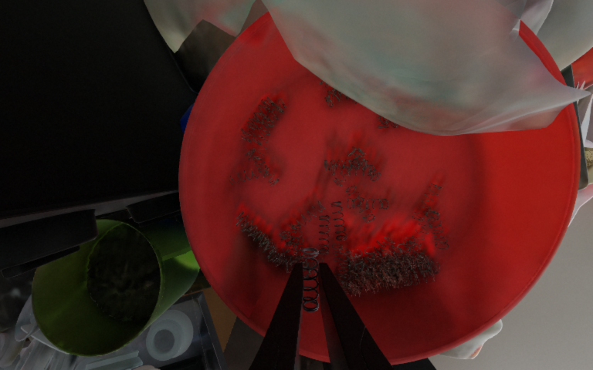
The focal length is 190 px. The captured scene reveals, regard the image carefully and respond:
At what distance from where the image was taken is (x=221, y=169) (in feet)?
0.424

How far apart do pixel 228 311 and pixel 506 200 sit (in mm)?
697

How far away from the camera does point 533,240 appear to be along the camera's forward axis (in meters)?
0.116

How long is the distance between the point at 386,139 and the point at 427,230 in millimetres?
81

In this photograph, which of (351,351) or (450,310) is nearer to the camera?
(351,351)

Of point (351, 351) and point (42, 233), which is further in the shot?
point (42, 233)

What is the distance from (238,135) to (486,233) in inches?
7.64

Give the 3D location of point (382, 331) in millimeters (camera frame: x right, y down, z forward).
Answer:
(63, 106, 135)

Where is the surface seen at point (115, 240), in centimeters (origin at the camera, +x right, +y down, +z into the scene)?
(-18.3, 5.7, 18.8)

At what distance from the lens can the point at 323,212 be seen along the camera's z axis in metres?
0.150

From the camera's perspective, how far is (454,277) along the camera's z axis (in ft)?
0.460

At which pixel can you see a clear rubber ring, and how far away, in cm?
(183,330), 20.8 cm

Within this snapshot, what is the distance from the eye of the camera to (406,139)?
0.142 metres

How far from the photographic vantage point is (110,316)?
183 millimetres

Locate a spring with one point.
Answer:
[306,287]

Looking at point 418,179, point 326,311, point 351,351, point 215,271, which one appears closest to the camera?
point 351,351

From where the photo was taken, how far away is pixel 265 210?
0.151 metres

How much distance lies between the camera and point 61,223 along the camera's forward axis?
0.087 metres

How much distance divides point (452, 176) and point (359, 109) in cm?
9.0
